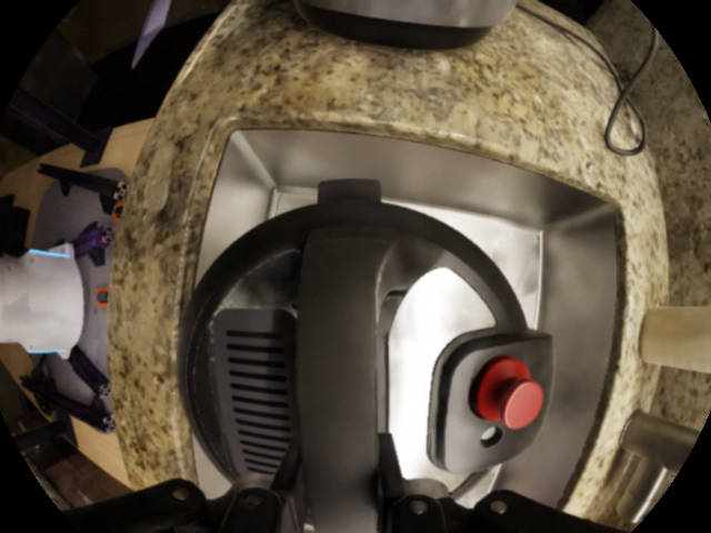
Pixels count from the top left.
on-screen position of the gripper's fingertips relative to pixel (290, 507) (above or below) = above
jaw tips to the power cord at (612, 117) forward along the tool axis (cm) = 4.4
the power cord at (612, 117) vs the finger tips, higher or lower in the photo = higher
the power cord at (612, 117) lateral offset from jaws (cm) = right by 27.2
